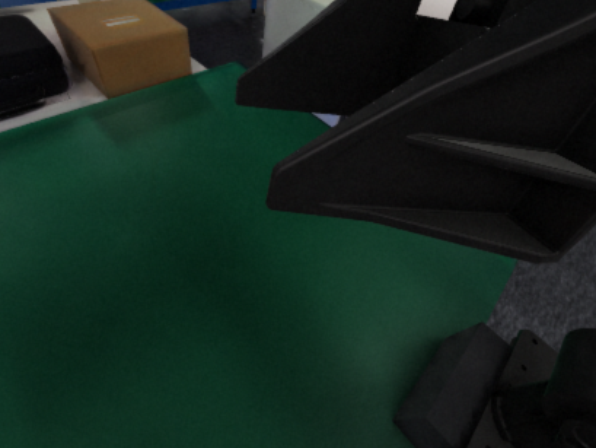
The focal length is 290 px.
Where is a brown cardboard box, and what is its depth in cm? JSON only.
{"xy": [118, 28], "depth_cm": 63.0}
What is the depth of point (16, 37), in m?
0.590
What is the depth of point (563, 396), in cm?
20.9
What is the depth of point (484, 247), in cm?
7.8
